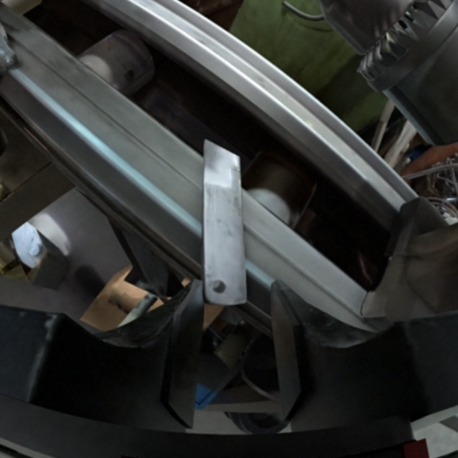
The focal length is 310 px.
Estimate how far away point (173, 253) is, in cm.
19.8
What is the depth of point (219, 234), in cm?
15.3
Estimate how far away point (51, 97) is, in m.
0.149
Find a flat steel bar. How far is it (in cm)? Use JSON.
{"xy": [221, 195], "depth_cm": 16.2}
